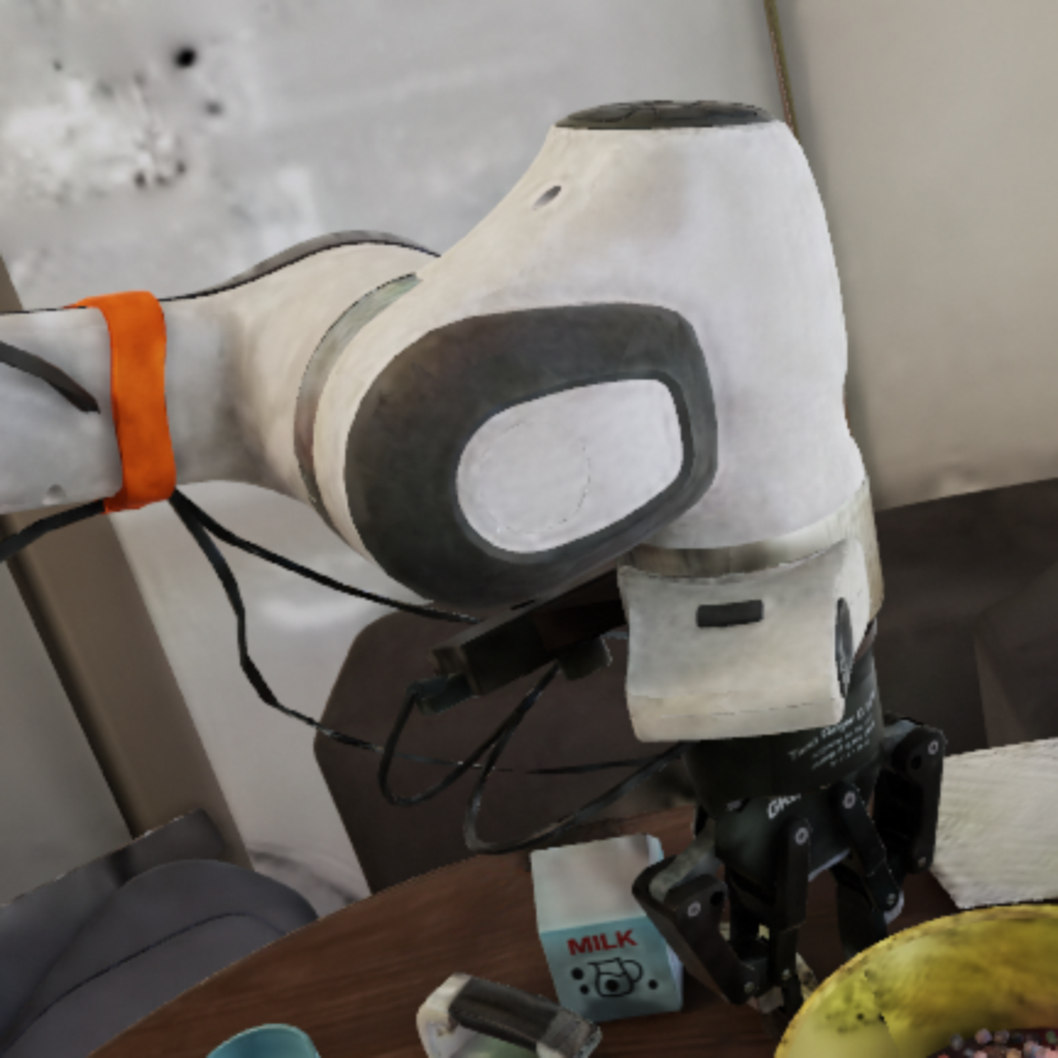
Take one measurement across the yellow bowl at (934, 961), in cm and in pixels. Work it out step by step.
Physical span ≈ 4.5 cm
Opposite edges: (1050, 906), (1050, 1027)
Apparent span = 1027 - 906 = 121 px
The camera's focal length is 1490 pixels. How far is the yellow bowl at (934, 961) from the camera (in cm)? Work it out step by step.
Distance = focal length × physical span / apparent span = 1490 × 4.5 / 121 = 55.4 cm
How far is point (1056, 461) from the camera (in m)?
1.862
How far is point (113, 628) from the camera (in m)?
2.019
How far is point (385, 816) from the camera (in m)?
1.667
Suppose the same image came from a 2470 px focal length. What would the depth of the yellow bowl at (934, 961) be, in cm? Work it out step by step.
Distance = focal length × physical span / apparent span = 2470 × 4.5 / 121 = 91.9 cm
